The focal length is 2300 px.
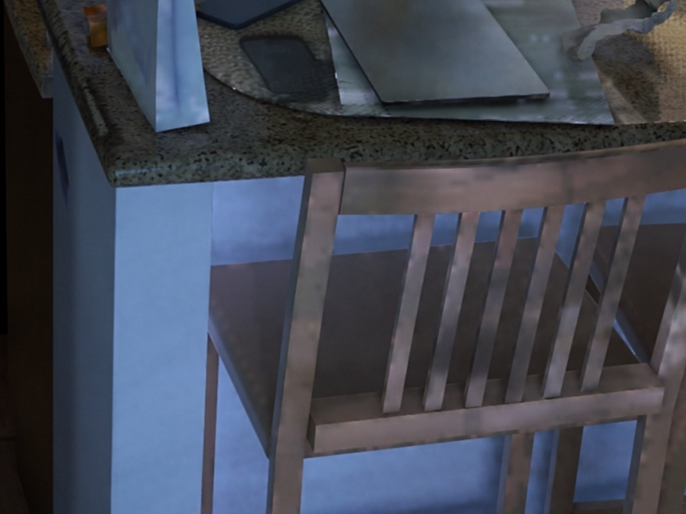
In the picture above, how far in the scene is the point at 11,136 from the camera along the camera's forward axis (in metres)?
3.304

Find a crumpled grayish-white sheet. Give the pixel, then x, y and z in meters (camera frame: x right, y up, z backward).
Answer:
(641, 22), at (0.347, 0.273, -2.669)

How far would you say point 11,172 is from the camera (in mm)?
3330

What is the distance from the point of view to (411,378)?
101.76 inches

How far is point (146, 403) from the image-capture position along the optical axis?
8.719ft

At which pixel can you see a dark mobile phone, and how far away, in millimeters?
(236, 5), 2757 millimeters

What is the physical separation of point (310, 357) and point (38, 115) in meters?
0.820

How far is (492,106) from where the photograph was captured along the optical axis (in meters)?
2.570

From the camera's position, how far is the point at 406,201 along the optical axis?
2253mm

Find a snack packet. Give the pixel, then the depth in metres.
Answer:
(100, 23), 2.667 metres

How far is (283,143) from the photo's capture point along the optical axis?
247.2 cm

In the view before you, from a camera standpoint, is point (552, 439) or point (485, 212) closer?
point (485, 212)

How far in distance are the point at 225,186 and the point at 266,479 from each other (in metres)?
0.457

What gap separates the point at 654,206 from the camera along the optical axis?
9.977 ft

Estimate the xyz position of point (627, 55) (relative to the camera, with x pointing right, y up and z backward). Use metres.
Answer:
(0.339, 0.240, -2.734)

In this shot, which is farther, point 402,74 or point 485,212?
point 485,212

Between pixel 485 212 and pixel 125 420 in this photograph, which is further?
pixel 485 212

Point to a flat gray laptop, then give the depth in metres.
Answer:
[439,42], 2.686 metres

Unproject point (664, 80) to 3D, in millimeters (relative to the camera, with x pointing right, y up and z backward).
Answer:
(375, 207, -2679)

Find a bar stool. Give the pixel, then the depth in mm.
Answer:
[502, 328], 2694 mm

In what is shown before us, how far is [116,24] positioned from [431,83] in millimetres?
361

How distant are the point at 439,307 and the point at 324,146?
1.108ft
